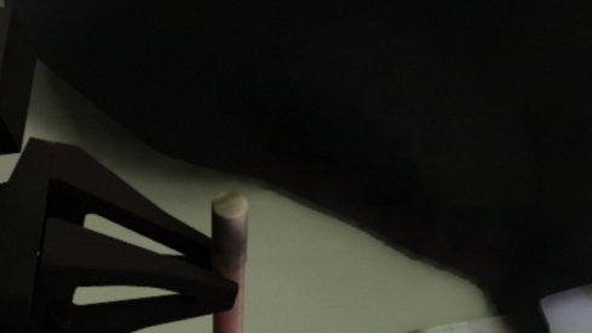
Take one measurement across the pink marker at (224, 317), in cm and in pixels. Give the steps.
True size ~ 1.2 cm
Endpoints: (212, 317), (243, 317)
Size in pixels = 243 - 212 = 31 px
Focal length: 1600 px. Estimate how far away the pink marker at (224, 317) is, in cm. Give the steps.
Depth = focal length * true size / size in pixels = 1600 * 1.2 / 31 = 61.9 cm
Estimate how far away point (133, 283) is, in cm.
56.7
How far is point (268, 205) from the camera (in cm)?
92.2
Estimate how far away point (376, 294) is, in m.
0.893
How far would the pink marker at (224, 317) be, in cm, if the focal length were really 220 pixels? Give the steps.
Depth = focal length * true size / size in pixels = 220 * 1.2 / 31 = 8.5 cm
